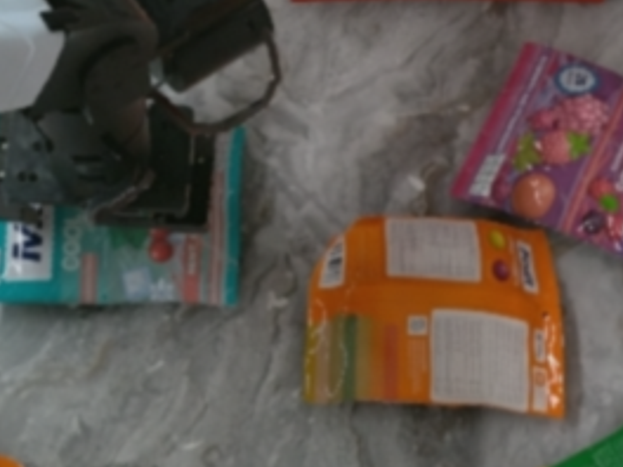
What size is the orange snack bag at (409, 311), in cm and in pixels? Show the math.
True span ≈ 15.2 cm
Edge pixels: (309, 305), (561, 321)
Span in the image = √((561 - 309)² + (321 - 305)²) = 253 px
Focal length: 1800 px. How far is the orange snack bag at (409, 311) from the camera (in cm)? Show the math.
Depth = focal length · true span / span in the image = 1800 · 15.2 / 253 = 108.1 cm
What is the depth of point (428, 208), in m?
1.125
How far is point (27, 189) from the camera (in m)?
0.993
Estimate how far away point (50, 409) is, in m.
1.063
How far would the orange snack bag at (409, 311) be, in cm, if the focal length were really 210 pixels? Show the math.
Depth = focal length · true span / span in the image = 210 · 15.2 / 253 = 12.6 cm
